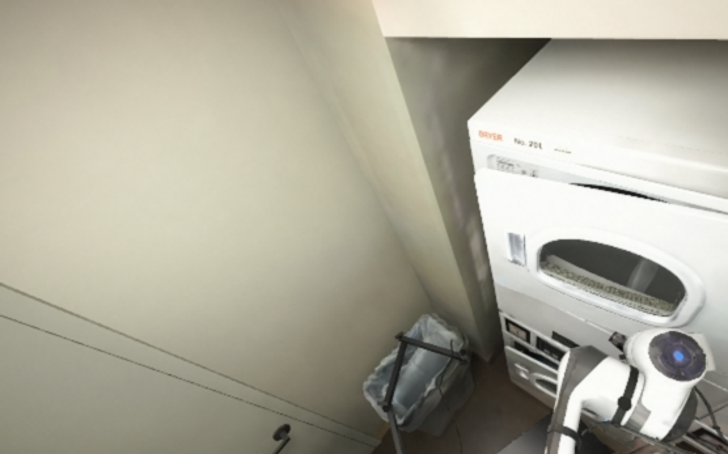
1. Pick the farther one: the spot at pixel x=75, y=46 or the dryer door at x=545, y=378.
The dryer door at x=545, y=378
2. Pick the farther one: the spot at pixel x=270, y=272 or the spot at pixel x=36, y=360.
The spot at pixel x=270, y=272
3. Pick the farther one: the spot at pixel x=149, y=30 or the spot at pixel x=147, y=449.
The spot at pixel x=147, y=449
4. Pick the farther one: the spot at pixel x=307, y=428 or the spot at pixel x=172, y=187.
The spot at pixel x=307, y=428
